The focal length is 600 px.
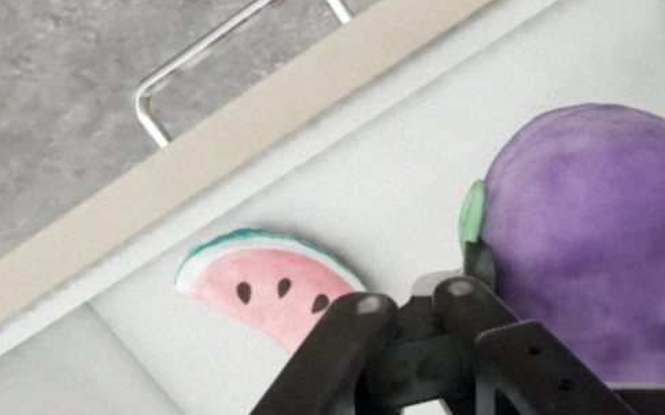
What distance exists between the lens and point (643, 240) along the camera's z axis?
0.117 m

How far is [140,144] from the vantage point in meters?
1.169

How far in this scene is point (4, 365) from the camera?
1.106 ft

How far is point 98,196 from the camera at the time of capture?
218 mm

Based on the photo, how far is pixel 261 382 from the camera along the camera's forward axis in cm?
38.9

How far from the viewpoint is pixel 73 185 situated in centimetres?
123.1

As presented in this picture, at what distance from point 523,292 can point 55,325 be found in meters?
0.305

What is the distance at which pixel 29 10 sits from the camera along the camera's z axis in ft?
3.679

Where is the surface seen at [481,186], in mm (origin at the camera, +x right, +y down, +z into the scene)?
(37, -5, 142)

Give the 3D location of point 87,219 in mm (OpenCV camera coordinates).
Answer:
(-80, 2, 222)

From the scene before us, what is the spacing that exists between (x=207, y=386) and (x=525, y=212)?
12.20 inches

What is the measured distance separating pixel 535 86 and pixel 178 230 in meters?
0.179

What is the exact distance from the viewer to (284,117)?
0.632 ft

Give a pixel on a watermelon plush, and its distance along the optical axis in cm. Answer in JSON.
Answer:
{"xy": [258, 273], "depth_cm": 30.8}
